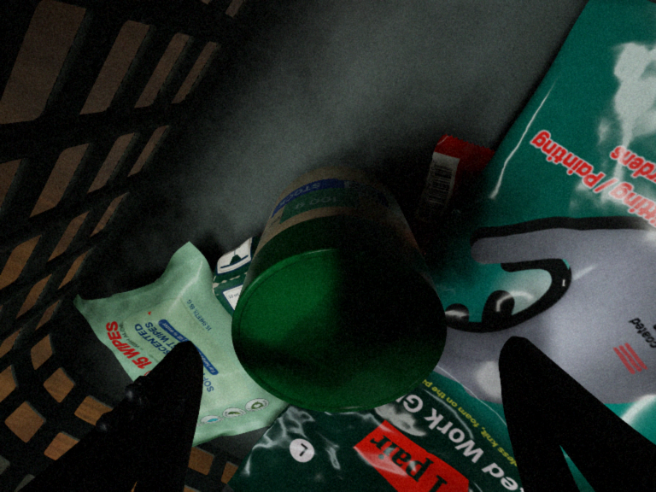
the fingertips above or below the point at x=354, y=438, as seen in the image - above
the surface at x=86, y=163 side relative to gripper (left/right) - left
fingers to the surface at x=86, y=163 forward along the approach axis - 3 cm
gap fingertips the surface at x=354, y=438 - 11 cm
